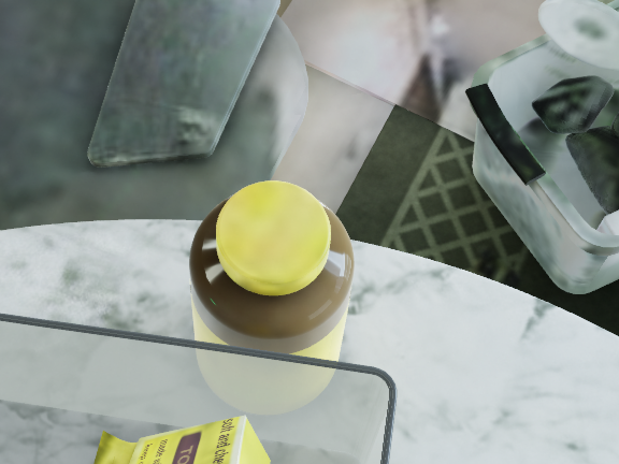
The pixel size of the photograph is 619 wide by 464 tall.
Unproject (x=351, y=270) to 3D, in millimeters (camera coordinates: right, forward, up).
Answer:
(20, 630, -18)

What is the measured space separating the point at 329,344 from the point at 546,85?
1.007 m

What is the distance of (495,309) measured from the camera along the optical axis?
764 millimetres

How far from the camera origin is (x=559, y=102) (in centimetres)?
153.7

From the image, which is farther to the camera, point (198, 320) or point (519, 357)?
point (519, 357)

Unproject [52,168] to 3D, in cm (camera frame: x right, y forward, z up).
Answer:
(-21.7, 111.5, 5.4)

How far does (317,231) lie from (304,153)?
105.6 centimetres

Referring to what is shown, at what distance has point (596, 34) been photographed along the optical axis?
1489 mm

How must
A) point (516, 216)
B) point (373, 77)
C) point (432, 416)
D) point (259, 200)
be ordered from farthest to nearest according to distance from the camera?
point (373, 77) > point (516, 216) > point (432, 416) > point (259, 200)

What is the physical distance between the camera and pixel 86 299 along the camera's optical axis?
75.6cm

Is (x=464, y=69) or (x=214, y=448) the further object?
(x=464, y=69)

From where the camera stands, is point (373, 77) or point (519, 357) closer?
point (519, 357)

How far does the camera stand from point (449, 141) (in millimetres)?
1665

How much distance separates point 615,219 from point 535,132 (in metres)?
0.249

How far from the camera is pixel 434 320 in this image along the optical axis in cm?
76.0

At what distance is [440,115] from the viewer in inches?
66.12

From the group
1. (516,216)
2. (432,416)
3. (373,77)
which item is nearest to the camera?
(432,416)

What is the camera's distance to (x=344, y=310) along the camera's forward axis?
0.648 m

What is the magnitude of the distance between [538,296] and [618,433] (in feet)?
2.785

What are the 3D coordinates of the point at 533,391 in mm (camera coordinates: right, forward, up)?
(127, 744, -90)

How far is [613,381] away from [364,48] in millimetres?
1028

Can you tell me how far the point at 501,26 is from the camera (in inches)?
68.65

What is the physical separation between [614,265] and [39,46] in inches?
27.75
